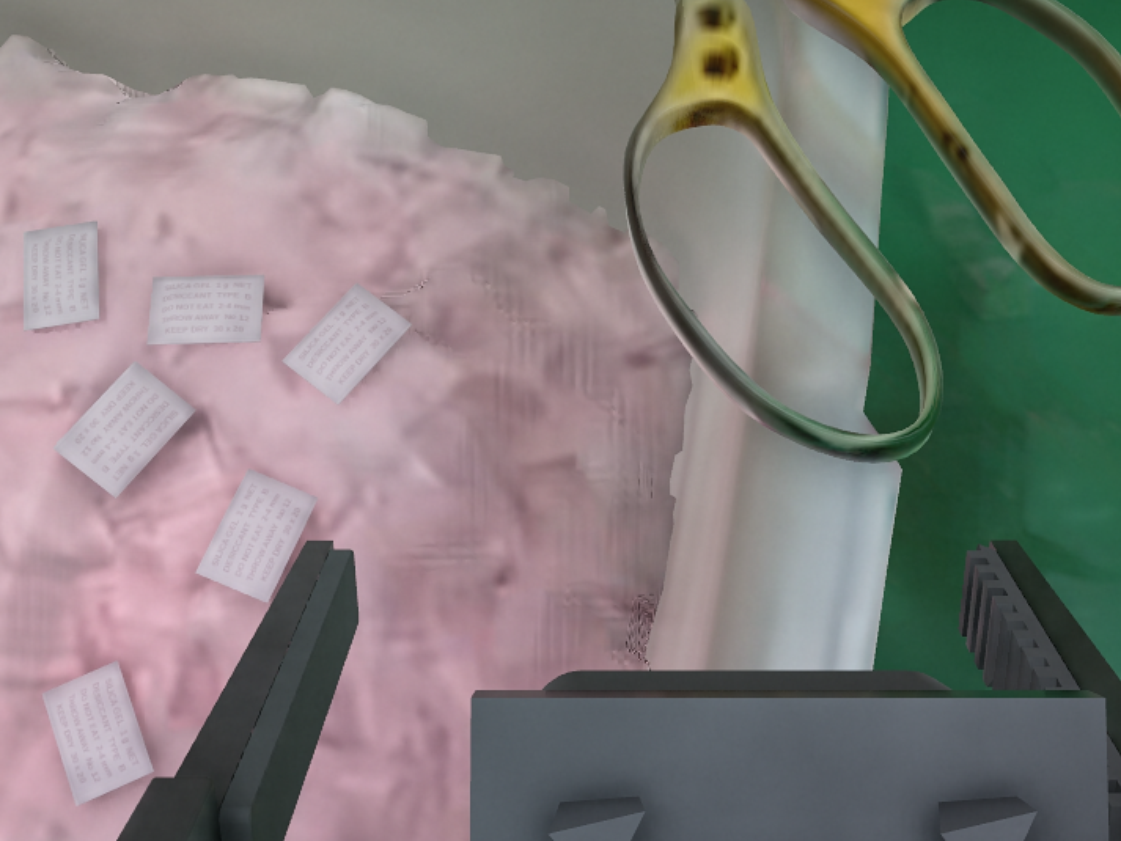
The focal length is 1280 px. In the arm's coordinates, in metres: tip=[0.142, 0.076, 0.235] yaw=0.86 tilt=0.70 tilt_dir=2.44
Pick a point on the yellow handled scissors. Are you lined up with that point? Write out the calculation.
Yellow handled scissors: pixel (702, 66)
Spot straight below the gripper: (637, 721)
Error right in the image ≈ 0.012 m
Error up in the image ≈ 0.116 m
Image right, in the arm's axes = (cos(yaw), sin(yaw)) = (cos(0.86), sin(0.86)) = (0.652, 0.758)
Image up, in the arm's axes = (-sin(yaw), cos(yaw)) = (-0.758, 0.652)
Move = error right × image right + error up × image up = 0.012 × (0.652, 0.758) + 0.116 × (-0.758, 0.652) = (-0.080, 0.085) m
Goal = tip + move = (0.142, 0.076) + (-0.080, 0.085) = (0.062, 0.161) m
Length of the move = √((-0.080)² + 0.085²) = 0.117 m
Lined up (within 0.02 m)? 0.117 ≥ 0.02, so no
